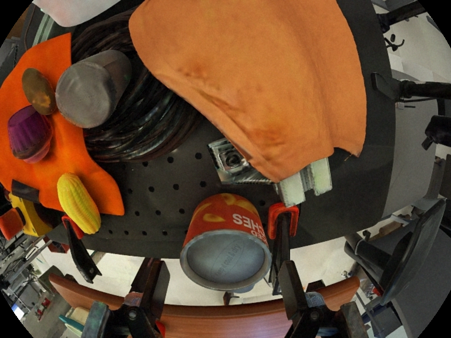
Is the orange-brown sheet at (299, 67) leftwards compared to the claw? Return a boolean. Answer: False
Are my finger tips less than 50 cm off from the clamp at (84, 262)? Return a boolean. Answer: True
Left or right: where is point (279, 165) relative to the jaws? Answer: Right
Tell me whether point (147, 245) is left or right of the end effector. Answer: Left
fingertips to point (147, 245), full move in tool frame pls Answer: 9.7 cm to the left, 5.9 cm down and 5.7 cm forward
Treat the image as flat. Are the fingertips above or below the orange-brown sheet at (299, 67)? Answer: Below
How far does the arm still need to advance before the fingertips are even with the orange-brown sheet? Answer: 2.2 cm
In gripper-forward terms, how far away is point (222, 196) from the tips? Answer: 4.7 cm
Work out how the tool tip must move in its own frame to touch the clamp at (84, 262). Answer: 19.9 cm to the left, 8.4 cm down and 2.1 cm forward
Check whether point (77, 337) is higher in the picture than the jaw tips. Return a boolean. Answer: False
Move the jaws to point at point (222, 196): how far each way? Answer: 0.2 cm to the left and 2.4 cm up
